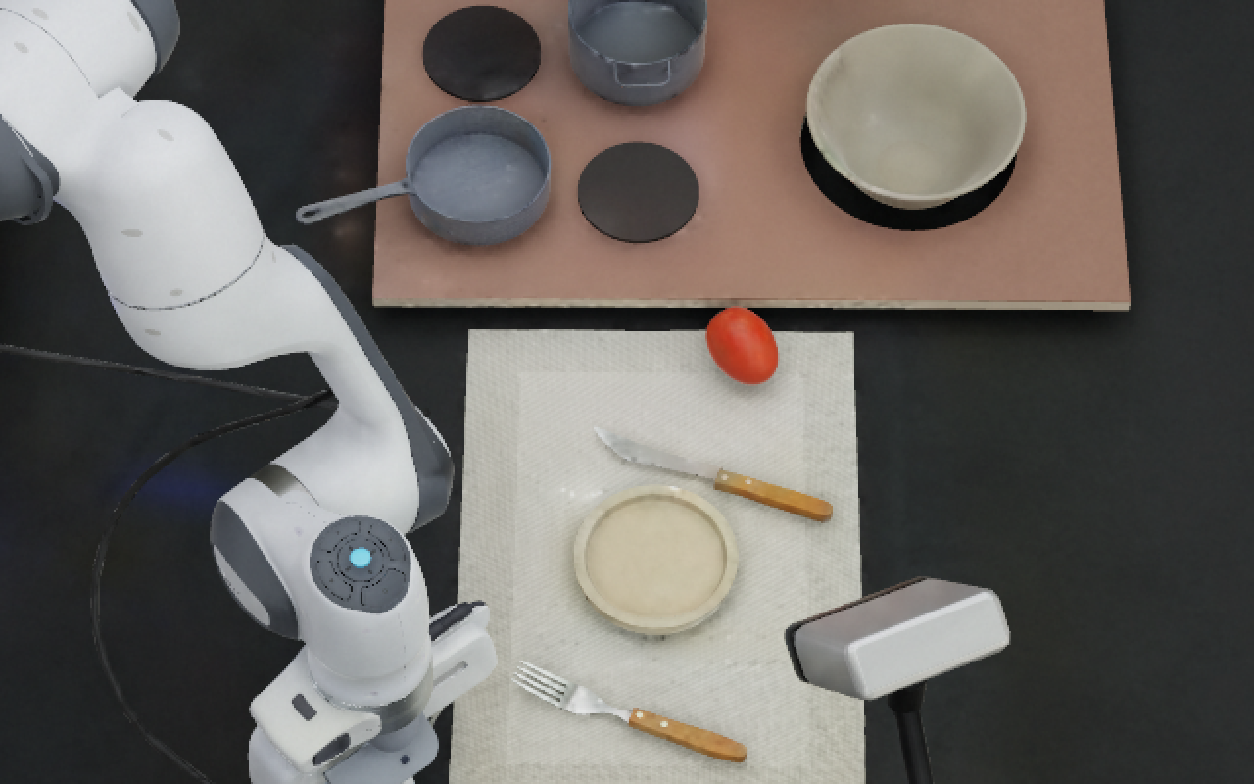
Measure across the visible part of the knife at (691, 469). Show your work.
Actual size ~ 19.5 cm
Endpoints: (601, 440), (832, 515)
Apparent size = sqrt((832 - 601)**2 + (515 - 440)**2) = 243 px
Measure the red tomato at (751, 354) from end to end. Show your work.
Actual size ~ 6.6 cm
Endpoints: (714, 317), (772, 376)
Apparent size = sqrt((772 - 714)**2 + (376 - 317)**2) = 83 px
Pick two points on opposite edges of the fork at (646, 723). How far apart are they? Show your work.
Actual size ~ 18.7 cm
Endpoints: (515, 675), (744, 760)
Apparent size = sqrt((744 - 515)**2 + (760 - 675)**2) = 244 px
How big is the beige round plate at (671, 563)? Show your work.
Actual size ~ 12.7 cm
Endpoints: (580, 584), (732, 533)
Apparent size = sqrt((732 - 580)**2 + (584 - 533)**2) = 160 px
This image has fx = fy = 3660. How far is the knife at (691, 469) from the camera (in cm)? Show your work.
Distance = focal length * actual size / apparent size = 3660 * 19.5 / 243 = 293.7 cm
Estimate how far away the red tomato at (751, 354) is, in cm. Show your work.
Distance = focal length * actual size / apparent size = 3660 * 6.6 / 83 = 291.0 cm
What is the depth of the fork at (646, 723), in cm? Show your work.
Distance = focal length * actual size / apparent size = 3660 * 18.7 / 244 = 280.5 cm
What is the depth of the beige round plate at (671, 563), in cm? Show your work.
Distance = focal length * actual size / apparent size = 3660 * 12.7 / 160 = 290.5 cm
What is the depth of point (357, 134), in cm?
308.2
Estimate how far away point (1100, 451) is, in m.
2.920
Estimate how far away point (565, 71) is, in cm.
306.7
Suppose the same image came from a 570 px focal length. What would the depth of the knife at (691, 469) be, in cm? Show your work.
Distance = focal length * actual size / apparent size = 570 * 19.5 / 243 = 45.7 cm
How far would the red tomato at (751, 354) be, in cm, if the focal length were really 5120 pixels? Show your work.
Distance = focal length * actual size / apparent size = 5120 * 6.6 / 83 = 407.1 cm
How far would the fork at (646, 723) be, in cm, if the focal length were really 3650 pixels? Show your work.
Distance = focal length * actual size / apparent size = 3650 * 18.7 / 244 = 279.7 cm
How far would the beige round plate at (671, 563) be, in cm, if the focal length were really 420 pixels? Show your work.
Distance = focal length * actual size / apparent size = 420 * 12.7 / 160 = 33.3 cm
